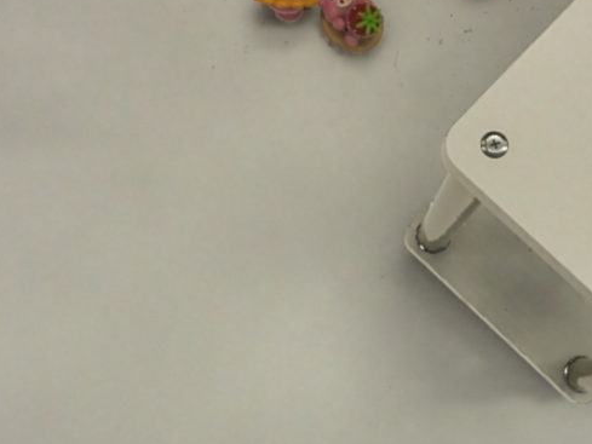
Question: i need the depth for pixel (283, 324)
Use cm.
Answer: The range from the camera to pixel (283, 324) is 67.8 cm.

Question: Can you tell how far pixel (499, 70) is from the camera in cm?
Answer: The range from the camera to pixel (499, 70) is 70.1 cm.

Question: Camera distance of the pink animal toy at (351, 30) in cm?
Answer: The camera's distance to the pink animal toy at (351, 30) comes out to 67.5 cm.

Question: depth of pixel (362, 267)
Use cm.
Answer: In this image, the depth of pixel (362, 267) is roughly 68.1 cm.

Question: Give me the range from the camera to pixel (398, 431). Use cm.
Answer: From the viewpoint of this photo, pixel (398, 431) is 65.6 cm away.

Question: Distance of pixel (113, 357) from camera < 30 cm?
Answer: nope

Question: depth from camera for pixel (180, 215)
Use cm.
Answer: From the viewpoint of this photo, pixel (180, 215) is 70.1 cm away.

